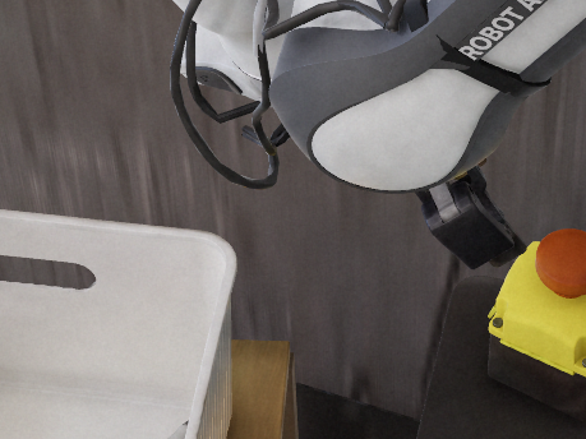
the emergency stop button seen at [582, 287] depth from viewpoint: 1.30 meters
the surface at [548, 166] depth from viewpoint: 1.64 meters
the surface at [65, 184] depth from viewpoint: 1.90 meters
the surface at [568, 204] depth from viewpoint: 1.66 meters
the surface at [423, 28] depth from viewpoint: 0.88 meters
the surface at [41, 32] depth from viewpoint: 1.75 meters
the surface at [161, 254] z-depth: 1.39 meters
